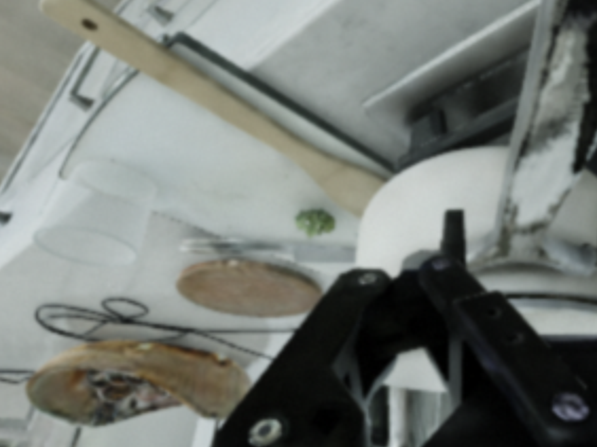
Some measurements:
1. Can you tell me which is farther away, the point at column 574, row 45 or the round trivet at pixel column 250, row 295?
The round trivet at pixel column 250, row 295.
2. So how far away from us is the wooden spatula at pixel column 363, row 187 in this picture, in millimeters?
409 mm.
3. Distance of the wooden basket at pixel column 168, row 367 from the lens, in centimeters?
90.2 cm.
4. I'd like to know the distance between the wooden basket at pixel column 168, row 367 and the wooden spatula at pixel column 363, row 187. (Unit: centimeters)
61.3 cm.
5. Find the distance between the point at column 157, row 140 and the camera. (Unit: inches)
16.1 in.
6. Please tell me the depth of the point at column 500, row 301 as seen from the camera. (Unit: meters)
0.093 m.
